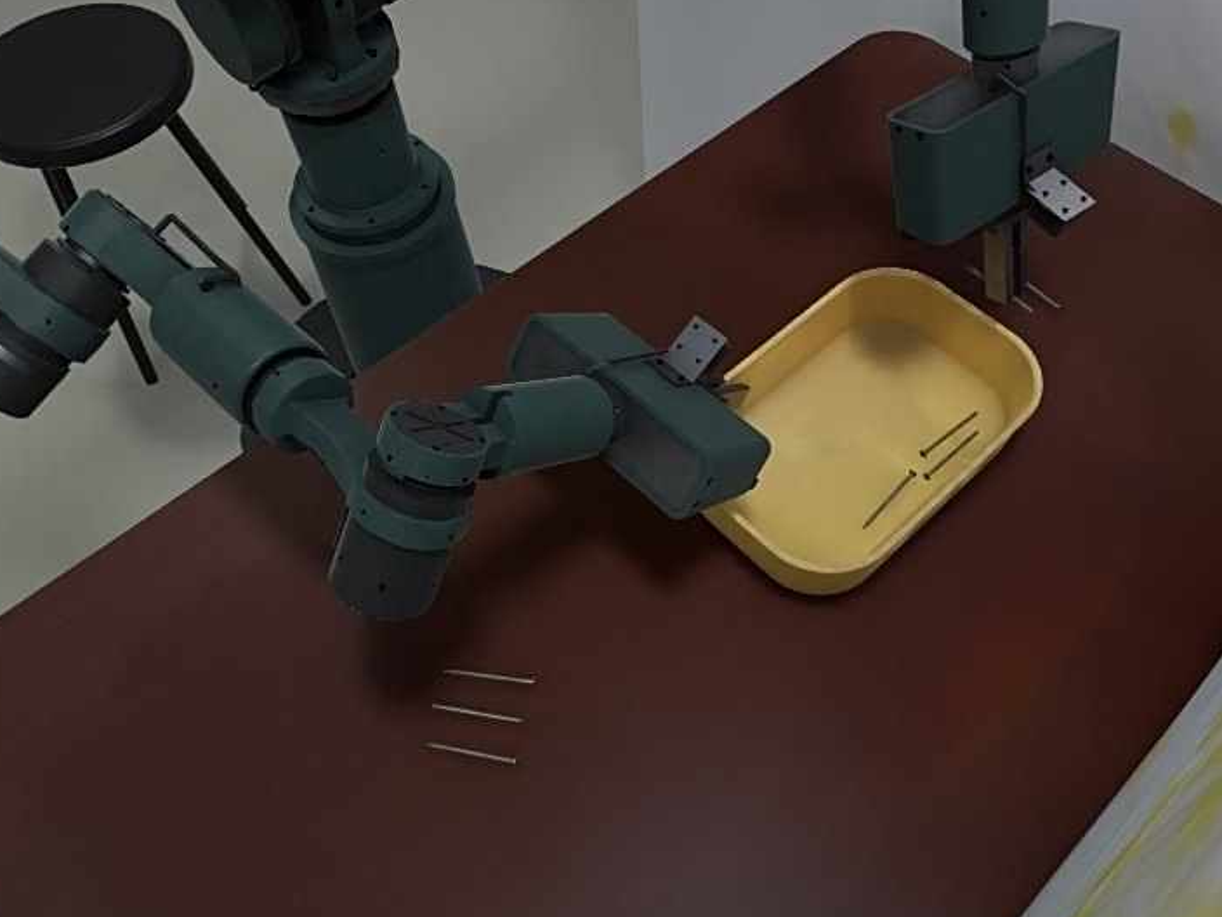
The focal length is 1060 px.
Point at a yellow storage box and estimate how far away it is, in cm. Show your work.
Location: (870, 337)
Endpoints: (774, 335), (939, 508)
Span in pixels = sqrt((939 - 774)^2 + (508 - 335)^2) = 239 px
Physical span ≈ 16.9 cm
Depth = focal length * physical span / span in pixels = 1060 * 16.9 / 239 = 75.0 cm
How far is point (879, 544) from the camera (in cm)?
72.1
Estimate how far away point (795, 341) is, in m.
0.764
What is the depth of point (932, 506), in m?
0.668
